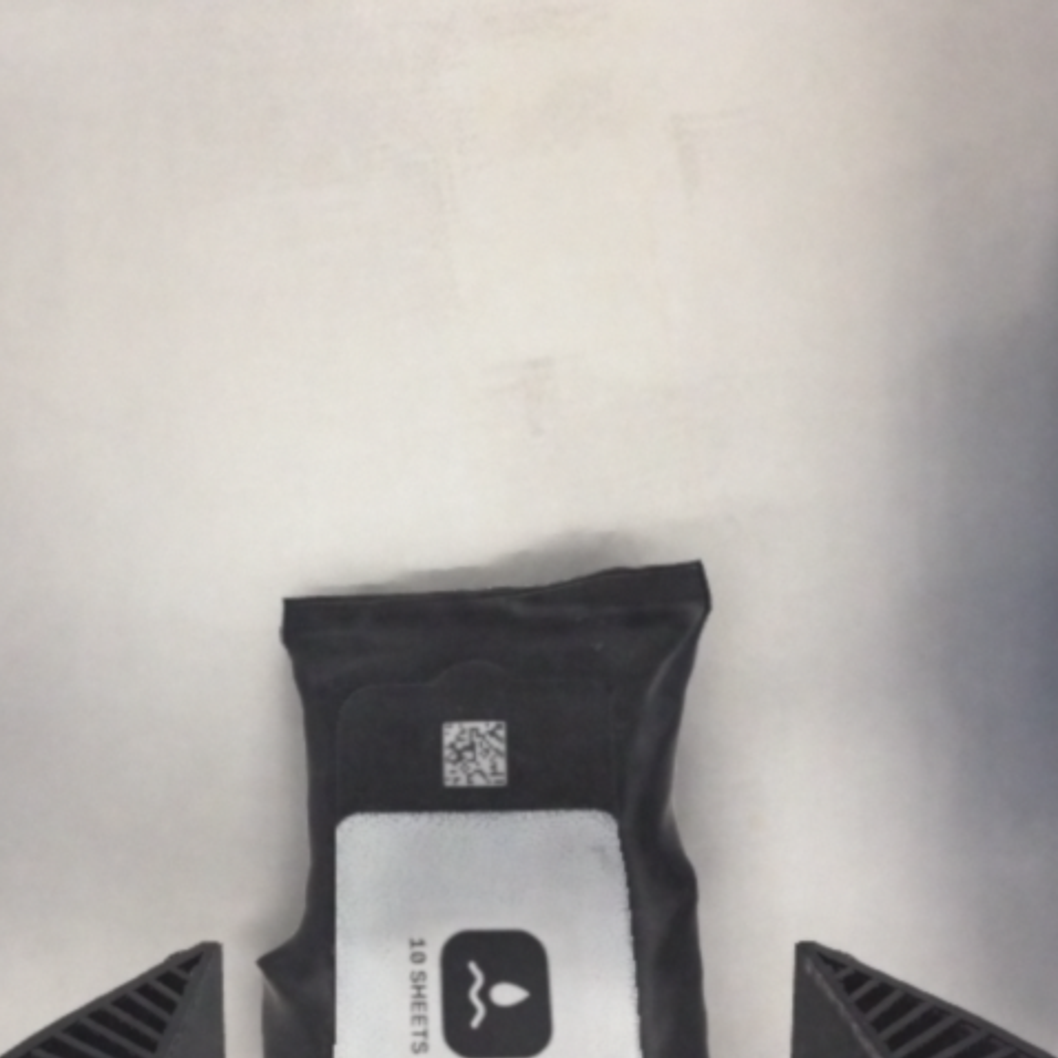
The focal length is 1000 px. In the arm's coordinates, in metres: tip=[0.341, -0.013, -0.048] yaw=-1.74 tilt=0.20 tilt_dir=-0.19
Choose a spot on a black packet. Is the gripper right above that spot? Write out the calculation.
Black packet: pixel (519, 908)
Going straight down, the gripper lands at: (498, 940)
Error right in the image ≈ 0.003 m
Error up in the image ≈ 0.006 m
Image right, in the arm's axes = (cos(yaw), sin(yaw)) = (cos(-1.74), sin(-1.74)) = (-0.168, -0.986)
Image up, in the arm's axes = (-sin(yaw), cos(yaw)) = (0.986, -0.168)
Move = error right × image right + error up × image up = 0.003 × (-0.168, -0.986) + 0.006 × (0.986, -0.168) = (0.005, -0.004) m
Target = tip + move = (0.341, -0.013) + (0.005, -0.004) = (0.346, -0.017) m
Length of the move = √(0.005² + (-0.004)²) = 0.006 m
Lined up (within 0.02 m)? 0.006 < 0.02, so yes
